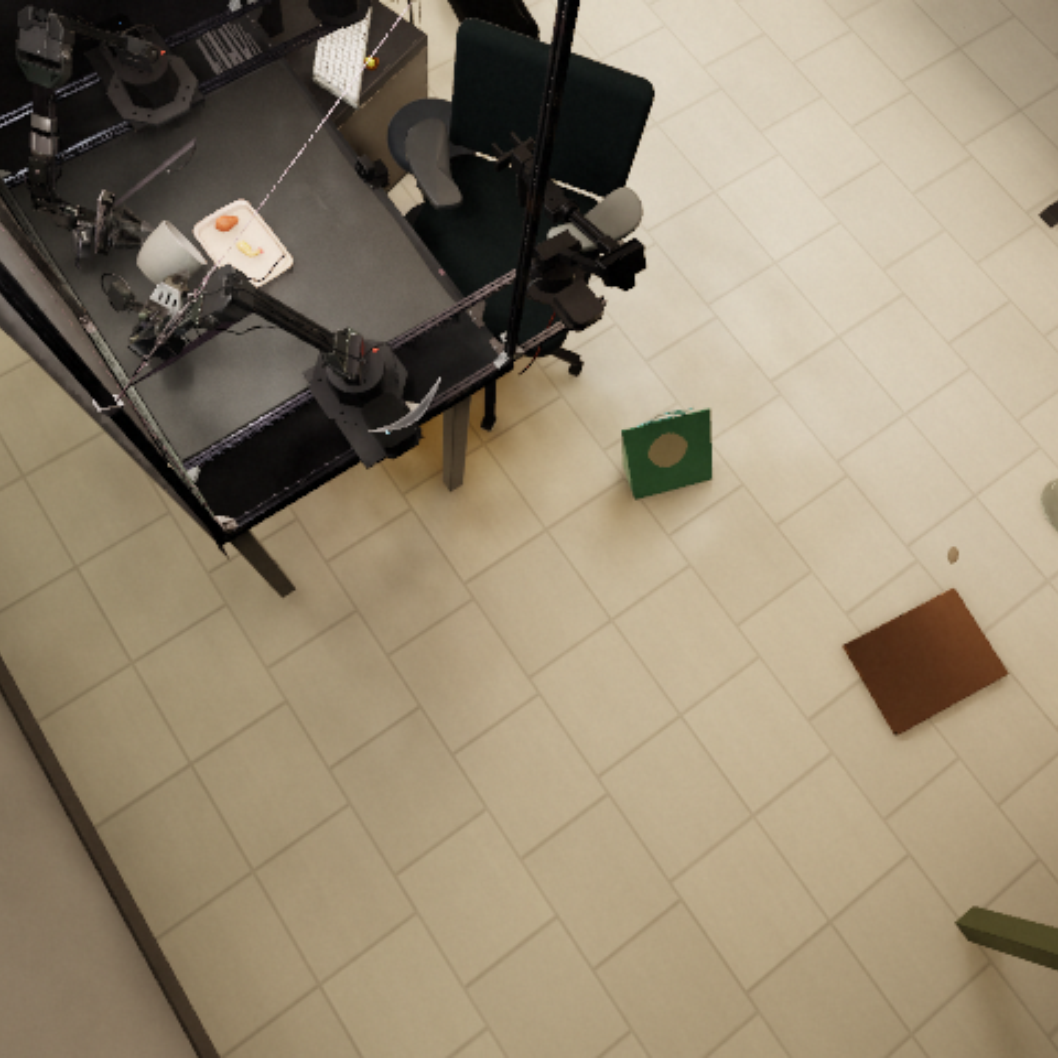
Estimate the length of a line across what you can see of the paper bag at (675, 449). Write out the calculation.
Real size ≈ 27.9 cm
Edge pixels: (621, 464), (711, 440)
Size in pixels = √((711 − 621)² + (464 − 440)²) = 93 px
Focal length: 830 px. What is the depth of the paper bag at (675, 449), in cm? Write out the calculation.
Depth = focal length × real size / size in pixels = 830 × 27.9 / 93 = 249.0 cm
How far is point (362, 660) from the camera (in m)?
2.467
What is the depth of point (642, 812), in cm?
239.6
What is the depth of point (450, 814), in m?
2.363
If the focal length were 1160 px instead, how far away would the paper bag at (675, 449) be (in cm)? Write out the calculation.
Depth = focal length × real size / size in pixels = 1160 × 27.9 / 93 = 348.0 cm
